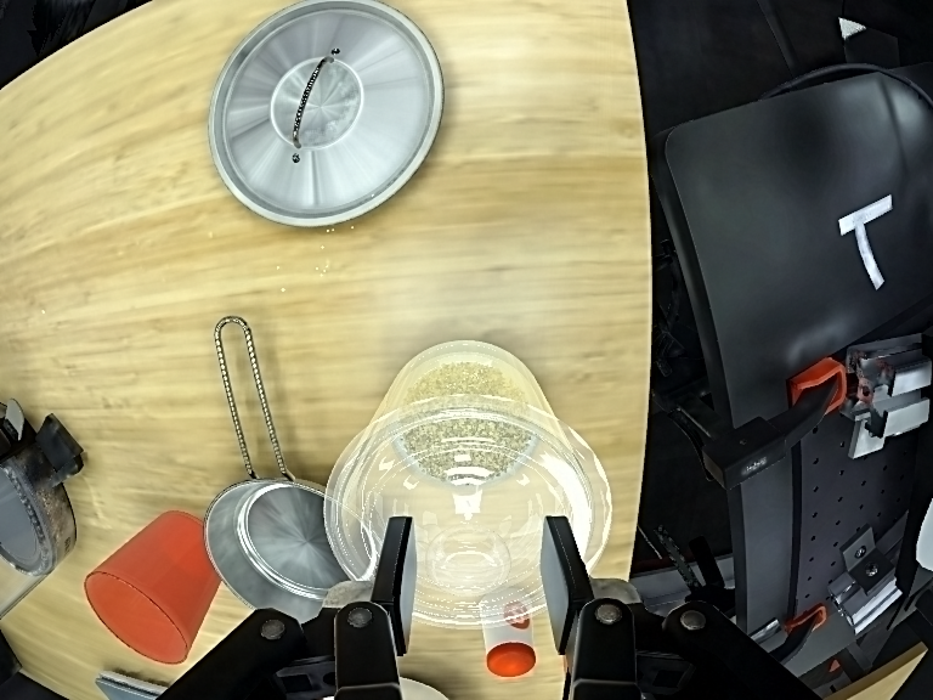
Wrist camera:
Operator: What's the camera depth reading for the silver pan lid at (286,146), in centimetres?
Robot: 19.1cm.
Operator: What's the camera depth reading for the spot at pixel (368,94), in centimetres?
Robot: 18.6cm.
Operator: What's the camera depth reading for the silver pan at (260,538), in centimetres?
Robot: 25.6cm.
Operator: What's the camera depth reading for the orange-red cup at (159,599), in centimetres?
Robot: 18.1cm.
Operator: What's the camera depth reading for the spot at pixel (525,16), in centimetres?
Robot: 18.2cm.
Operator: What's the camera depth reading for the spot at pixel (322,569), in centimetres?
Robot: 26.1cm.
Operator: From the wrist camera, does the orange-red cup at (159,599) show up left or right of the gripper?
Robot: Left.
Operator: In which lateral direction, left or right, does the silver pan lid at (286,146) sit relative to the gripper?
Robot: Left.
